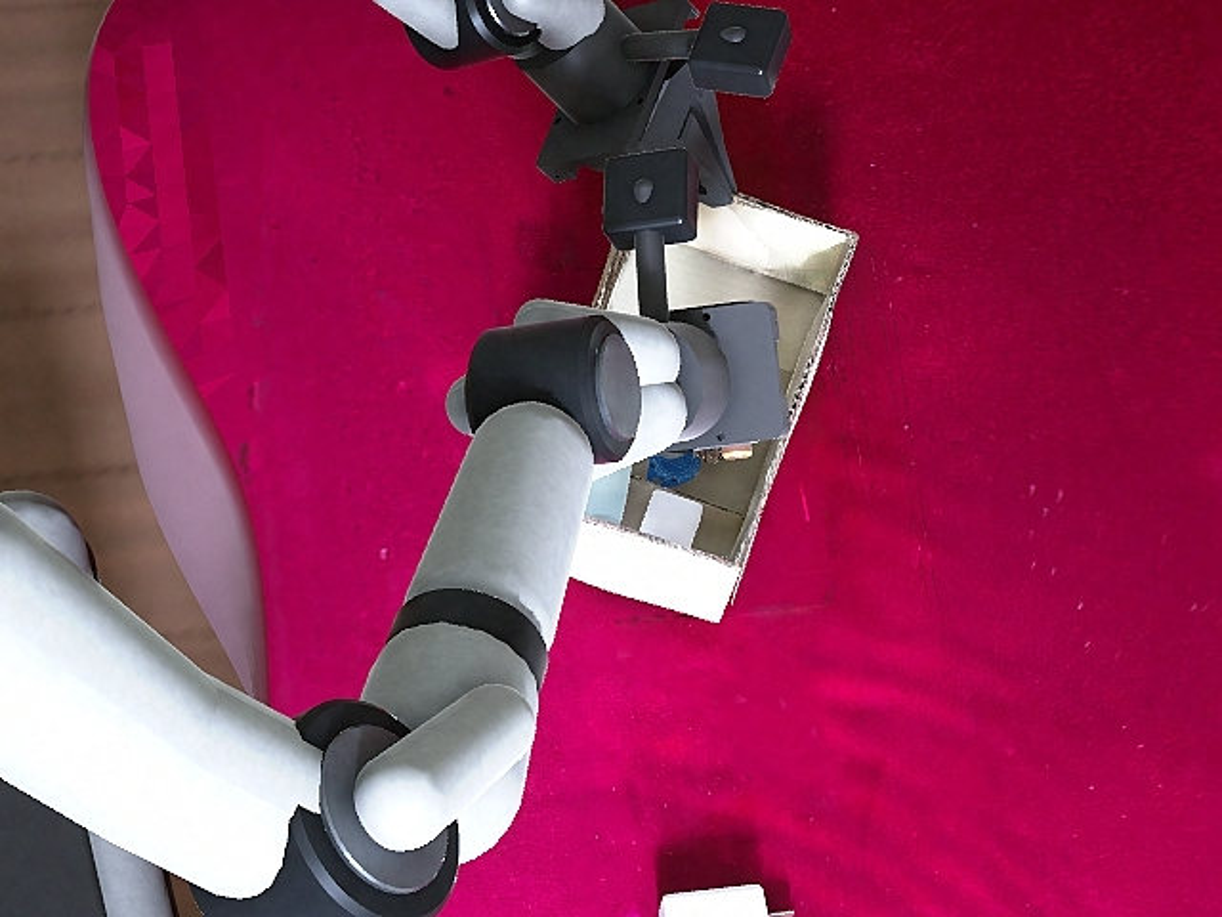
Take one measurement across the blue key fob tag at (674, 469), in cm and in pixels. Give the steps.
Real size: about 2.8 cm
Opposite edges: (647, 473), (700, 467)
Apparent size = sqrt((700 - 647)^2 + (473 - 467)^2) = 53 px
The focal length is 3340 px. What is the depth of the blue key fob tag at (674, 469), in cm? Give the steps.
Distance from the camera = focal length * real size / apparent size = 3340 * 2.8 / 53 = 176.5 cm
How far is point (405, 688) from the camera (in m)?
1.269
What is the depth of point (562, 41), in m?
1.658
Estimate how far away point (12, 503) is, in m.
2.007
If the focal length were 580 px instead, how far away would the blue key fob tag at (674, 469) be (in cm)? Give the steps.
Distance from the camera = focal length * real size / apparent size = 580 * 2.8 / 53 = 30.6 cm
